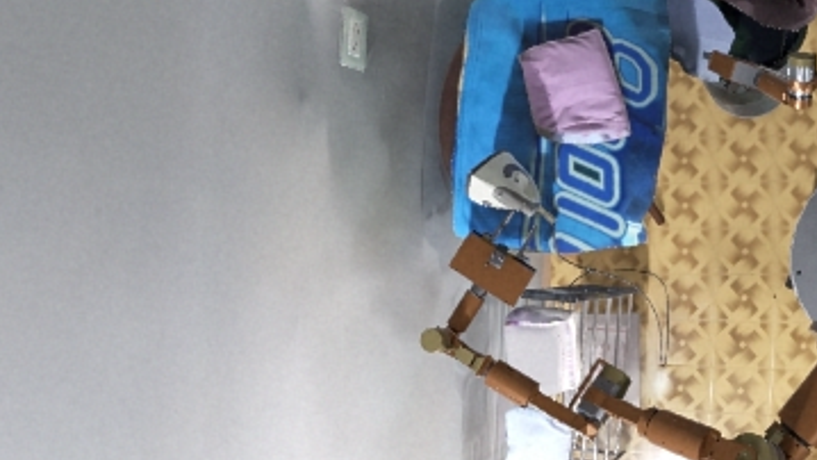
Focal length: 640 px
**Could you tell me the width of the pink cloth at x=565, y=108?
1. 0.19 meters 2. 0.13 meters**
1.

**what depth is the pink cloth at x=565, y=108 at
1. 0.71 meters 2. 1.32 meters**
2.

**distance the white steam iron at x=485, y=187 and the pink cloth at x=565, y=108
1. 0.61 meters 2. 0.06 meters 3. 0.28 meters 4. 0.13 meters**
3.

